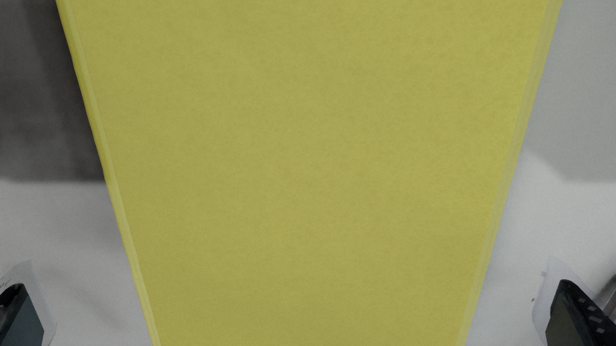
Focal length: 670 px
Question: Depth-wise, the surface at [65, 300] or the surface at [601, 5]: which comes first?
Answer: the surface at [601, 5]

Question: Depth-wise, the surface at [18, 132] or the surface at [82, 284]: which comes first?
Answer: the surface at [18, 132]

Question: Depth-wise, the surface at [532, 280] or the surface at [563, 44]: which comes first?
Answer: the surface at [563, 44]

Question: What's the z-distance of the surface at [591, 33] from the camera?
Answer: approx. 13.2 centimetres

Question: Give an estimate of the distance between the surface at [65, 300] and the surface at [532, 280].
Answer: approx. 13.3 centimetres

